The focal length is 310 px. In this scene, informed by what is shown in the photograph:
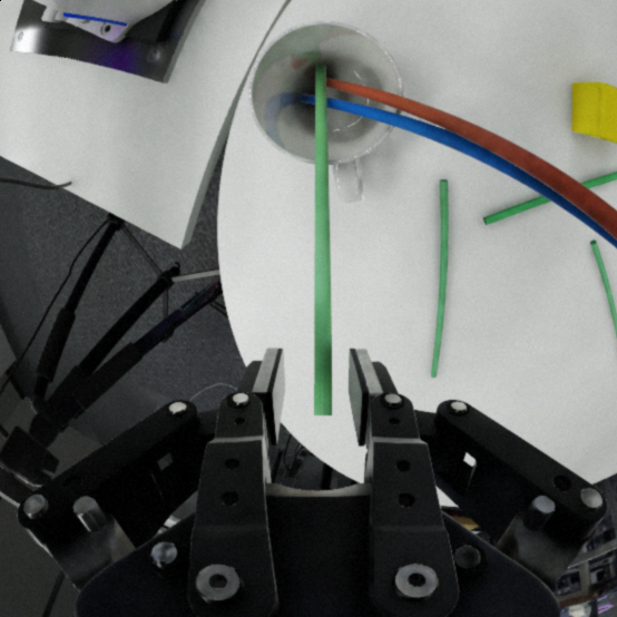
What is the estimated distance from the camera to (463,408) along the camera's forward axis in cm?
7.6

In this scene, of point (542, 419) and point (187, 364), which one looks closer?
point (542, 419)

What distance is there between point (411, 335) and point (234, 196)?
0.252 metres

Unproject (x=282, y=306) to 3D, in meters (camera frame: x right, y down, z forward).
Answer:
(-0.031, -0.002, 0.366)

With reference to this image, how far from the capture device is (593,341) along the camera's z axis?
298 millimetres

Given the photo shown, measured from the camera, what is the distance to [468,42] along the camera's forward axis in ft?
0.561

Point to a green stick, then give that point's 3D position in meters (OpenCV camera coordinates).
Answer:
[319, 383], at (0.005, 0.033, 0.133)

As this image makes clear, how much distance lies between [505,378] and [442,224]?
0.247 m

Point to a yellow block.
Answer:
(594, 110)

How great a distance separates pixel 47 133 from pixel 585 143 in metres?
0.629

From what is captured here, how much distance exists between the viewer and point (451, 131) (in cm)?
11.8

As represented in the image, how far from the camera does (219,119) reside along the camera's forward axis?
254 millimetres

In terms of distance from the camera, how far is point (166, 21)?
0.182 meters

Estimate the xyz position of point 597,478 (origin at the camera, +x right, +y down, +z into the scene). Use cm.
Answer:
(79.8, 45.3, 49.6)

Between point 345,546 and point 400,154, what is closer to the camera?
point 345,546

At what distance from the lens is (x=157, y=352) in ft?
5.398

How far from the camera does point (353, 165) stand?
0.605 ft

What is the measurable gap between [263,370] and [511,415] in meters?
0.476

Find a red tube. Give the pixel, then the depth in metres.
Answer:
(587, 204), 0.067 metres
